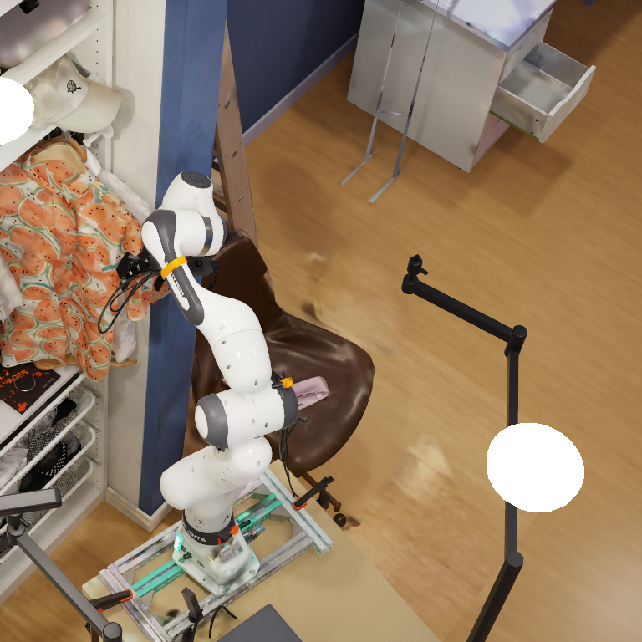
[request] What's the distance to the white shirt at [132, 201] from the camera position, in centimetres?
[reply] 336 centimeters
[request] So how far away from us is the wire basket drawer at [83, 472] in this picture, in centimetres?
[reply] 448 centimeters
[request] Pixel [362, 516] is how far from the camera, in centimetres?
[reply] 472 centimeters
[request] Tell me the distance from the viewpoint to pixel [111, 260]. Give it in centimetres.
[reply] 343 centimeters
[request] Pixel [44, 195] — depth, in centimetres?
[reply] 337 centimeters
